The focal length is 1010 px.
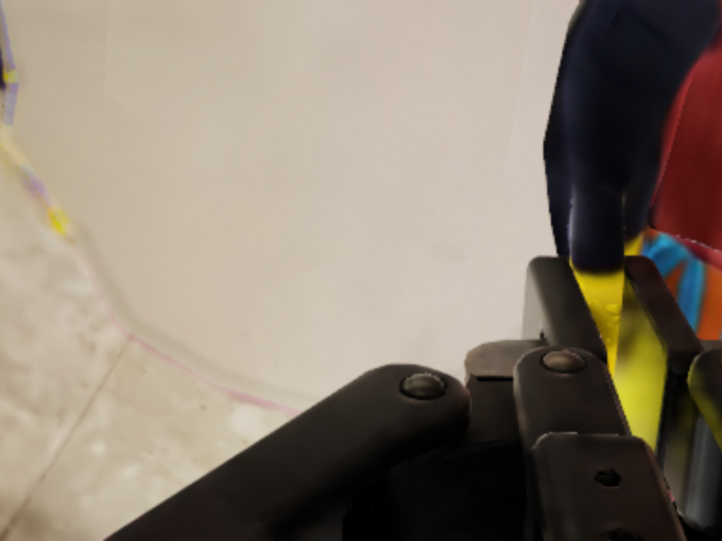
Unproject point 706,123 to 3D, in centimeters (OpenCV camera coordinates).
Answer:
(6.0, -2.6, 17.5)

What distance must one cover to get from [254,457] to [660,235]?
9.7 centimetres

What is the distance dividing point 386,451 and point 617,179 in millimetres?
75

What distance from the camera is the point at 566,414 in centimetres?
11.2

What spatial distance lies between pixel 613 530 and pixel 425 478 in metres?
0.03

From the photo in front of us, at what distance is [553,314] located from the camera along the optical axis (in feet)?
0.47

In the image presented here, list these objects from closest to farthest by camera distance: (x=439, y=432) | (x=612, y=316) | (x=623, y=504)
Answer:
1. (x=623, y=504)
2. (x=439, y=432)
3. (x=612, y=316)

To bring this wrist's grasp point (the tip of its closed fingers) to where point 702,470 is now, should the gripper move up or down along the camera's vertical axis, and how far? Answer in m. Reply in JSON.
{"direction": "down", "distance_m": 0.018}

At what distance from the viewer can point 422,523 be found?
11.9cm

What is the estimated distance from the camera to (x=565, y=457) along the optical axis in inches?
3.82

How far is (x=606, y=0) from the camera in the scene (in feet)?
0.57

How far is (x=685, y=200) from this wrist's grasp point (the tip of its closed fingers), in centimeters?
2.6

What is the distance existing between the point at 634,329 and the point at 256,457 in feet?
0.22

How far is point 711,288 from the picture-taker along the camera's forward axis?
18.7 centimetres

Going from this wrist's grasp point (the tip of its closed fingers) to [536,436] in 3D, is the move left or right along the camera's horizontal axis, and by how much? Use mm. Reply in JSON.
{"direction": "left", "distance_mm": 19}

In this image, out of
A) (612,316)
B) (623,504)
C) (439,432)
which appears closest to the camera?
(623,504)

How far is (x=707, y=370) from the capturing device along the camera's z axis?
121mm

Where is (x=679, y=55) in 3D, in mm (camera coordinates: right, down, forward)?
(56, -38, 176)

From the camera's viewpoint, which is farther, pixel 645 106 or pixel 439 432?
pixel 645 106

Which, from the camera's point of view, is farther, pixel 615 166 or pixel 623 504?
pixel 615 166

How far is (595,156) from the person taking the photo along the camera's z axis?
0.17m

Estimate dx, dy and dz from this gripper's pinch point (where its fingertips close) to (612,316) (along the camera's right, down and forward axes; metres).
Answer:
(0.001, 0.001, -0.013)

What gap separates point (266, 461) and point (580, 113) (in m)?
0.09

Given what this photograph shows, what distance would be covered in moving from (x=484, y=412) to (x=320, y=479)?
2.9cm

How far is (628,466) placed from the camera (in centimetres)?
9.6

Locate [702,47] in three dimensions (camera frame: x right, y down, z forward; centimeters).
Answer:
(6.1, -4.0, 17.8)
